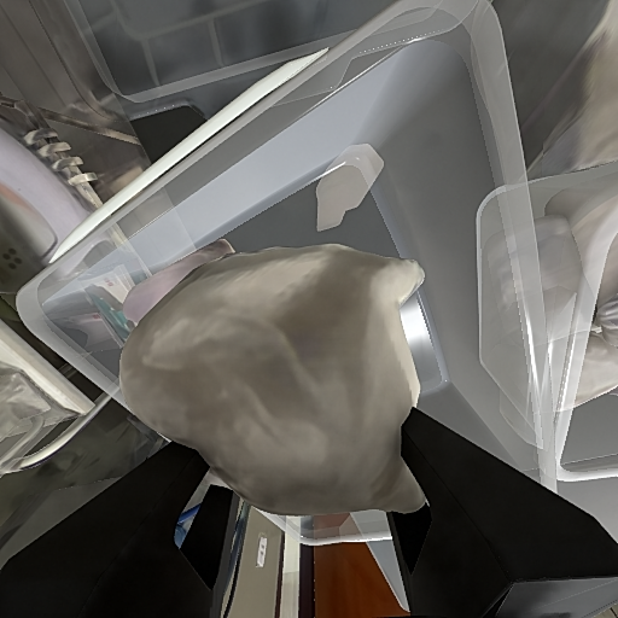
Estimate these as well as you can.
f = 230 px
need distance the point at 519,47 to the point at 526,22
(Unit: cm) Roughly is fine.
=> Somewhere around 1 centimetre.
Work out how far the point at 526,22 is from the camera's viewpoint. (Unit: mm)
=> 140 millimetres or so.
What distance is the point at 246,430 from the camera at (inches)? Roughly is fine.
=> Close to 2 inches.
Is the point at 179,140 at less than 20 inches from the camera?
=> yes
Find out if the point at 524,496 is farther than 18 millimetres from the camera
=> yes
